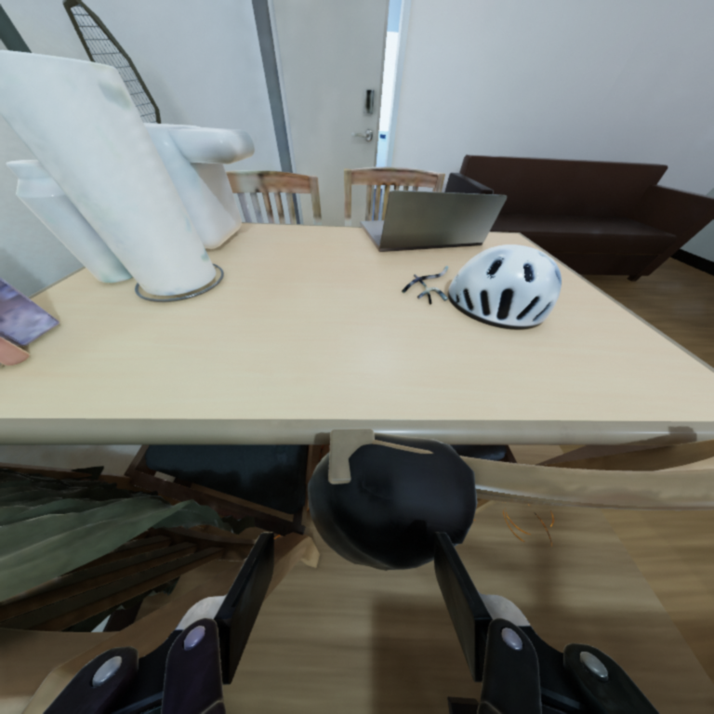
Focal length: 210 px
### What depth does the camera see the chair at (363, 176) at?
1: 97.5 cm
2: 61.2 cm
1

### I'd like the distance from the camera to the open laptop at (414, 213).
1: 111.3 cm
2: 54.8 cm
2

### Depth-wise, which is further back, the white helmet at (515, 271) or the green cloth at (67, 536)?
1: the green cloth
2: the white helmet
2

### Depth of the point at (70, 264) from the viewer?
1: 84.1 cm
2: 143.3 cm
3: 28.9 cm
4: 49.3 cm
4

### Please estimate how far the white helmet at (515, 271) lies from the black cap at (434, 495).
1: 39.4 cm
2: 70.5 cm
1

